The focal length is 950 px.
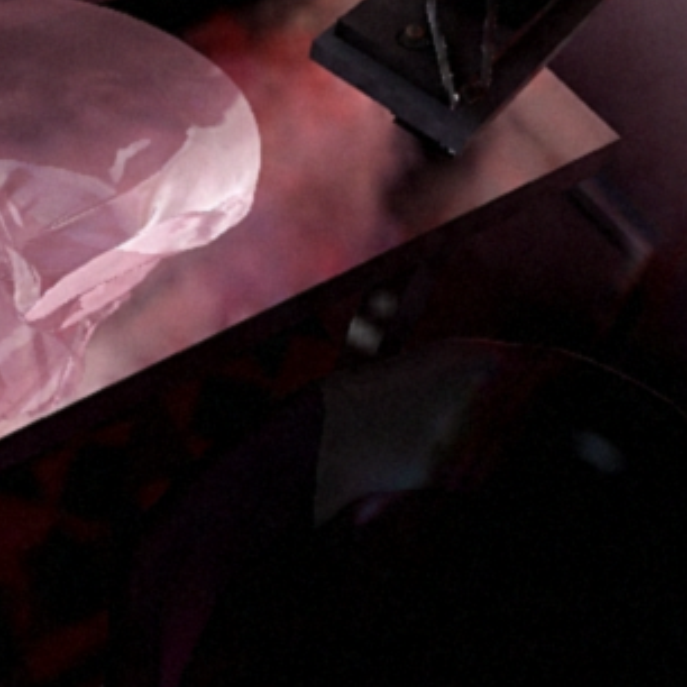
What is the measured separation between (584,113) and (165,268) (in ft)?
1.052

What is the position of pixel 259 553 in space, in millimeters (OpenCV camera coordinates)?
(-80, 192, 898)

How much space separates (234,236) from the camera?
543 mm

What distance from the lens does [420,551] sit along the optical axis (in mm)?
955

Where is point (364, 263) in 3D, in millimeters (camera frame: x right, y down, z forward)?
(12, -47, 557)

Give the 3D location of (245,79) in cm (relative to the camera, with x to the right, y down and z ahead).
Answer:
(-6.4, -17.5, 61.0)

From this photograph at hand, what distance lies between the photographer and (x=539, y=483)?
3.124 feet

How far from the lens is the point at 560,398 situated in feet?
2.889

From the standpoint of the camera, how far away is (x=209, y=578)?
0.840m

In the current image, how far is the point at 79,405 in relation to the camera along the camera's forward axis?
47.7cm

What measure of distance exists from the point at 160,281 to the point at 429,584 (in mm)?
529

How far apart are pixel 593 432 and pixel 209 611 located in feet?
1.243

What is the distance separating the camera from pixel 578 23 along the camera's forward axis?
1.753ft

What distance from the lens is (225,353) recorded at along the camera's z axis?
539 mm

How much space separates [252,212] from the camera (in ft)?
1.822

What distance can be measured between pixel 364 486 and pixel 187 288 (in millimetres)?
482

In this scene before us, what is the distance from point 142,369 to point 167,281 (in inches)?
2.22

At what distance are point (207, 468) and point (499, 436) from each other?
0.315 meters
